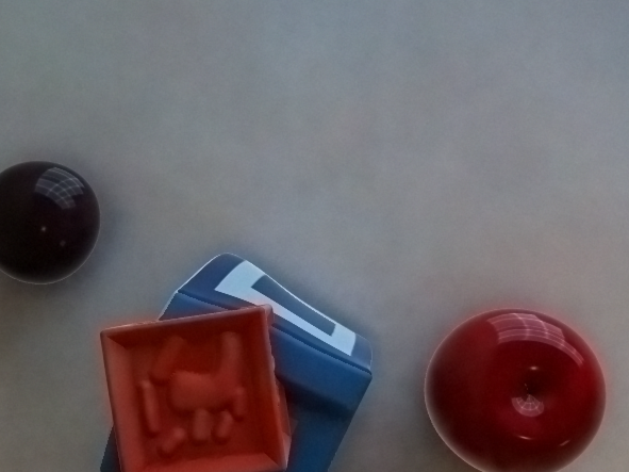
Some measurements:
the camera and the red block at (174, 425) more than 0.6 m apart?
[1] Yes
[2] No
2
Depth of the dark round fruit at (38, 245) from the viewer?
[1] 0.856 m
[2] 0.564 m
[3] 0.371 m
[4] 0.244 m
3
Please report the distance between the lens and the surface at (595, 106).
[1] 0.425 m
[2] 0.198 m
1
